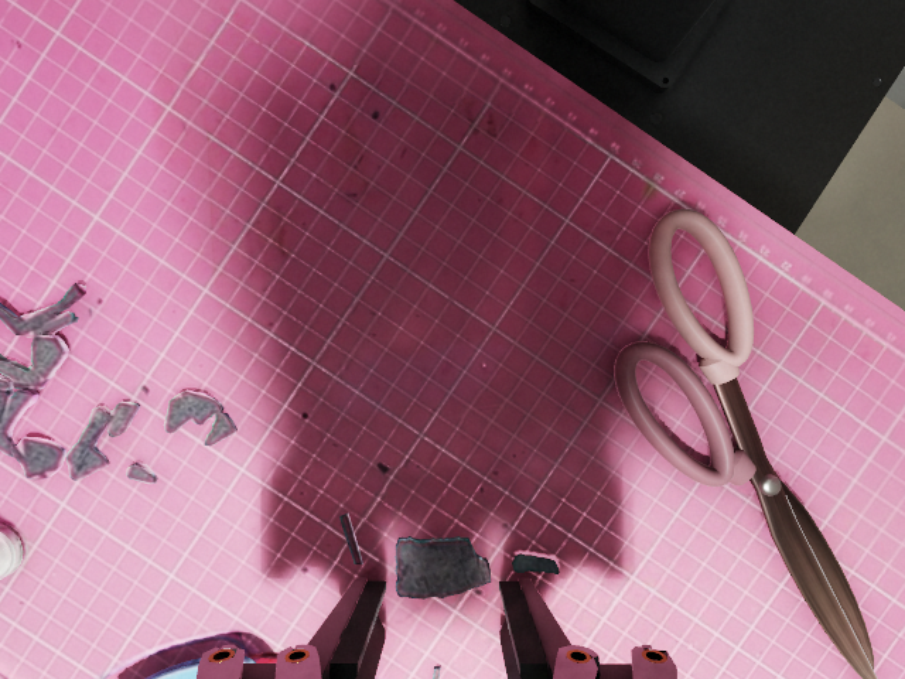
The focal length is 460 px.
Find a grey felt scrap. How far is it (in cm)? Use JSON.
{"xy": [48, 454], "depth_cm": 17.8}
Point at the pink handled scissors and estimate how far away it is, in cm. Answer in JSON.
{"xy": [816, 573], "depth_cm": 17.4}
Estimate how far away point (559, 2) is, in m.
0.470
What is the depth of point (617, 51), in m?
0.471
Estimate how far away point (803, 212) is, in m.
0.487
